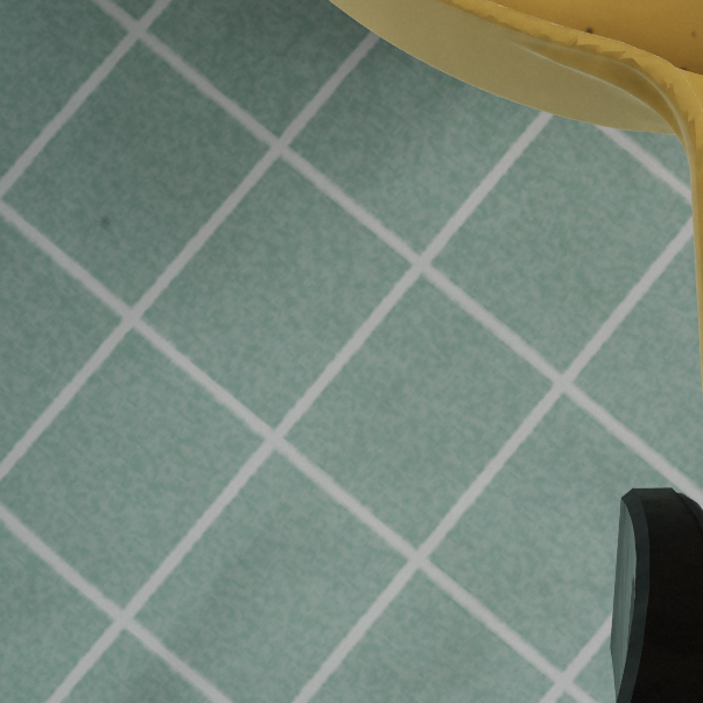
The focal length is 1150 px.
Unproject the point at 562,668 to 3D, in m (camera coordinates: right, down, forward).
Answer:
(0.043, 0.065, 0.237)

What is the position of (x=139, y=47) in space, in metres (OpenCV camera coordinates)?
(-0.045, -0.065, 0.246)

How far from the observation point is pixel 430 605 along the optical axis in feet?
0.78

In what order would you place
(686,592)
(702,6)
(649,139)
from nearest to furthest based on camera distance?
(686,592) < (702,6) < (649,139)

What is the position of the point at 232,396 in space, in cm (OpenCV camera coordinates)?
(-2.4, 0.9, 24.0)

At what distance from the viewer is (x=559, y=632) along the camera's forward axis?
0.24 m

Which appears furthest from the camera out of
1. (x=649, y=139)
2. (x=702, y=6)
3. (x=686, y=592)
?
(x=649, y=139)

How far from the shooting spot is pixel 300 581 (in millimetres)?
238

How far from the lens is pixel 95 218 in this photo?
0.804 ft

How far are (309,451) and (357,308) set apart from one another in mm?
31

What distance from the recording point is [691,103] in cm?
11.7

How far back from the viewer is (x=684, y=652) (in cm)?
8.2

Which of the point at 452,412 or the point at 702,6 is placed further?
the point at 452,412

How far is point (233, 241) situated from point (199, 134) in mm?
24

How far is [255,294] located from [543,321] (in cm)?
6.0

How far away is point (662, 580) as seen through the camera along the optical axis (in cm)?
9.3

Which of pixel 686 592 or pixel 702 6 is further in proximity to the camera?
pixel 702 6

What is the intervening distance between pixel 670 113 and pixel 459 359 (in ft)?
0.40

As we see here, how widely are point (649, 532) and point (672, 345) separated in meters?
0.14

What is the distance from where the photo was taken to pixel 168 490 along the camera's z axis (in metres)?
0.24

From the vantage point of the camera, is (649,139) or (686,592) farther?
(649,139)

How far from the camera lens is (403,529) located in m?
0.24

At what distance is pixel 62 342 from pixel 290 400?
0.05m
